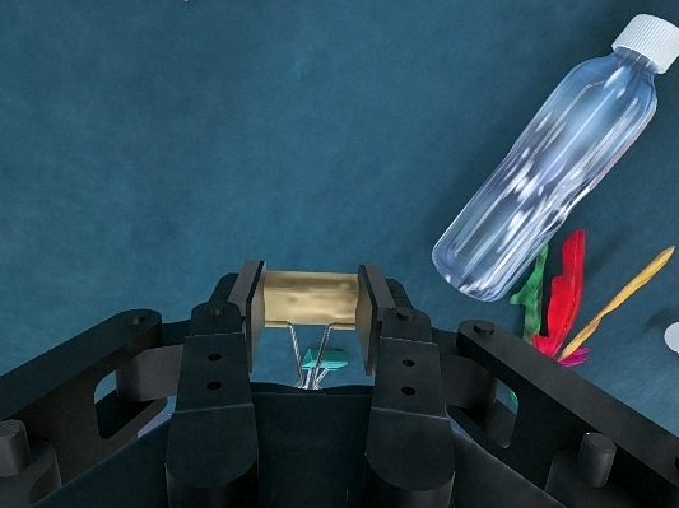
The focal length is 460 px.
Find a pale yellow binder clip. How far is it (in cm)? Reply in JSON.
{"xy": [292, 290], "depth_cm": 15.5}
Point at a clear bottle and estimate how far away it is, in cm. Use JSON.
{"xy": [578, 130], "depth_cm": 25.1}
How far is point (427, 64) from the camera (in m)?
0.253
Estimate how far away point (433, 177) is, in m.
0.299
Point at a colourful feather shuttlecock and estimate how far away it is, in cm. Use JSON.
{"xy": [561, 310], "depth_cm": 38.7}
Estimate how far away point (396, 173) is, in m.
0.290
